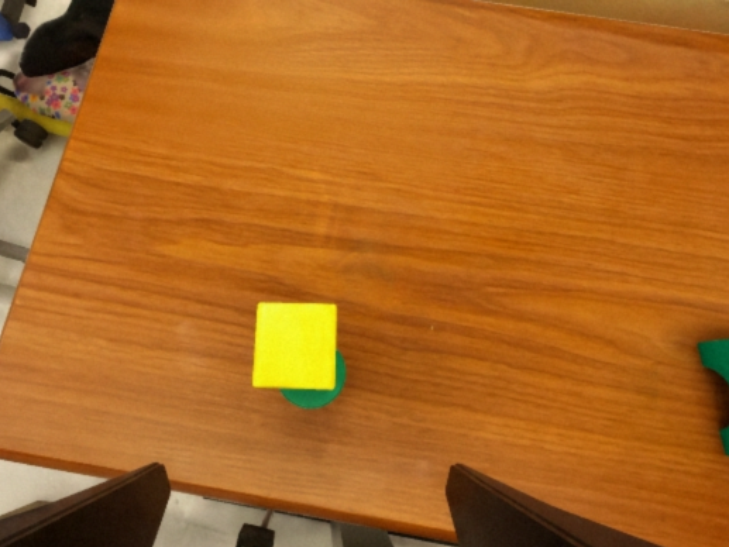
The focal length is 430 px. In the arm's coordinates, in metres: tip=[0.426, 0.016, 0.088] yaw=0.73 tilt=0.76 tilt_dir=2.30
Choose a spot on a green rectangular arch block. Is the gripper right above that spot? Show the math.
Green rectangular arch block: at (717, 354)
Going straight down, the gripper lands at: (315, 428)
Offset right in the picture ~ 0.215 m
Offset up in the picture ~ 0.038 m
Picture right, in the arm's axes = (cos(yaw), sin(yaw)) = (cos(0.73), sin(0.73)) = (0.745, 0.667)
Picture up, in the arm's axes = (-sin(yaw), cos(yaw)) = (-0.667, 0.745)
Move = offset right * picture right + offset up * picture up = 0.215 * (0.745, 0.667) + 0.038 * (-0.667, 0.745) = (0.135, 0.172) m
Target = tip + move = (0.426, 0.016) + (0.135, 0.172) = (0.561, 0.188) m
Length of the move = sqrt(0.135**2 + 0.172**2) = 0.219 m
Lined up (within 0.02 m)? 0.219 >= 0.02, so no
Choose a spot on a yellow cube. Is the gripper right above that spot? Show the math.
Yellow cube: at (278, 357)
Going straight down, the gripper lands at: (315, 428)
Offset right in the picture ~ -0.011 m
Offset up in the picture ~ 0.033 m
Picture right, in the arm's axes = (cos(yaw), sin(yaw)) = (cos(0.73), sin(0.73)) = (0.745, 0.667)
Picture up, in the arm's axes = (-sin(yaw), cos(yaw)) = (-0.667, 0.745)
Move = offset right * picture right + offset up * picture up = -0.011 * (0.745, 0.667) + 0.033 * (-0.667, 0.745) = (-0.030, 0.017) m
Target = tip + move = (0.426, 0.016) + (-0.030, 0.017) = (0.396, 0.033) m
Length of the move = sqrt((-0.030)**2 + 0.017**2) = 0.034 m
Lined up (within 0.02 m)? 0.034 >= 0.02, so no
